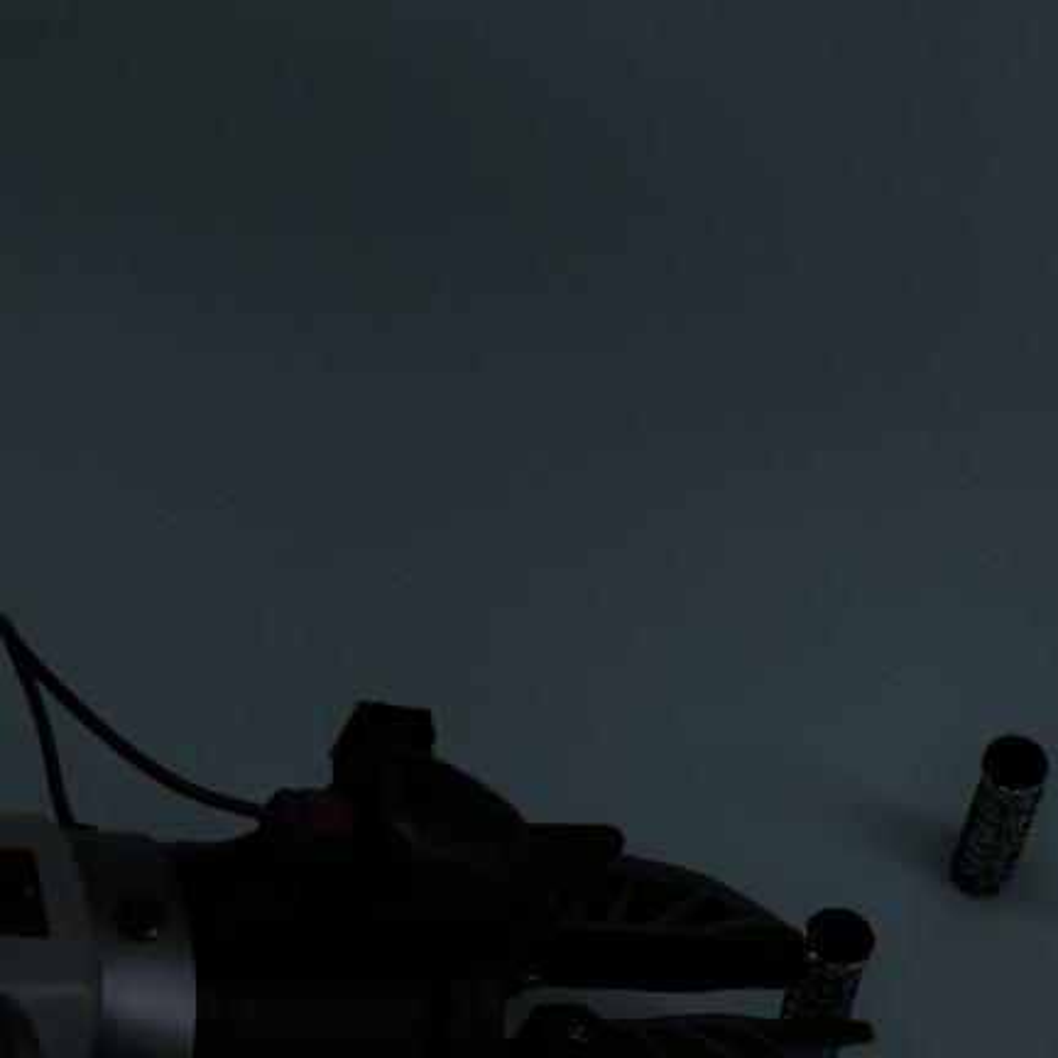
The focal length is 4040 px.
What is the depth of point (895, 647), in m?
1.049
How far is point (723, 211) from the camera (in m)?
1.110
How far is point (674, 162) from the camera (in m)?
1.116
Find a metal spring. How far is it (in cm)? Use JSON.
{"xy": [983, 892], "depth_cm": 101.3}
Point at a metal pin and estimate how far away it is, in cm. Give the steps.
Pixel: (841, 953)
Edges: (803, 946), (874, 946)
Span in the image = 874 - 803 = 71 px
True span: about 1.6 cm
Depth = focal length * true span / span in the image = 4040 * 1.6 / 71 = 91.0 cm
